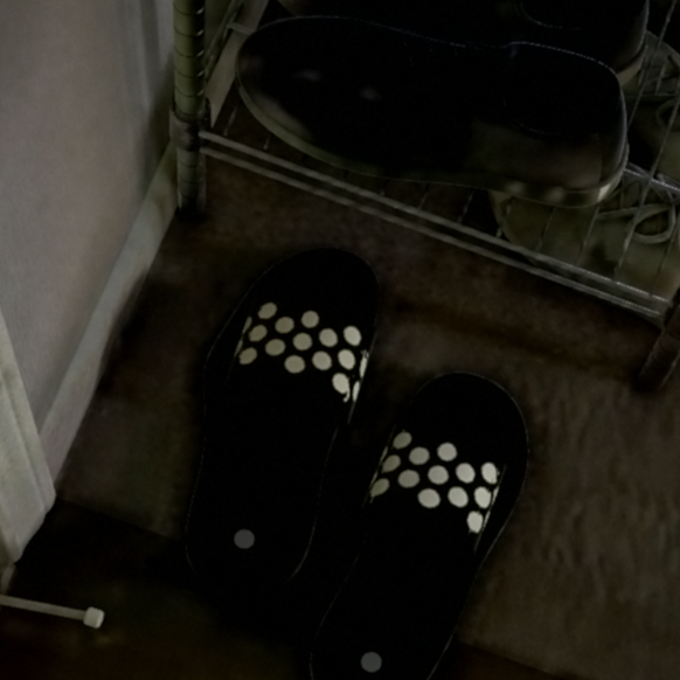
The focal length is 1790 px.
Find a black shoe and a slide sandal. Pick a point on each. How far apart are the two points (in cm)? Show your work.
Black shoe: at (515, 130), depth ≈ 125.8 cm
Slide sandal: at (470, 483), depth ≈ 134.6 cm
Gap across the image ≈ 24.8 cm
Depth gap = 134.6 − 125.8 = 8.8 cm
Distance = √(gap across the image² + depth gap²) = √(24.8² + 8.8²) = 26.3 cm
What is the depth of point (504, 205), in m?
1.447
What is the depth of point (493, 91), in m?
1.249
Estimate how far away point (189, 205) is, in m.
1.425
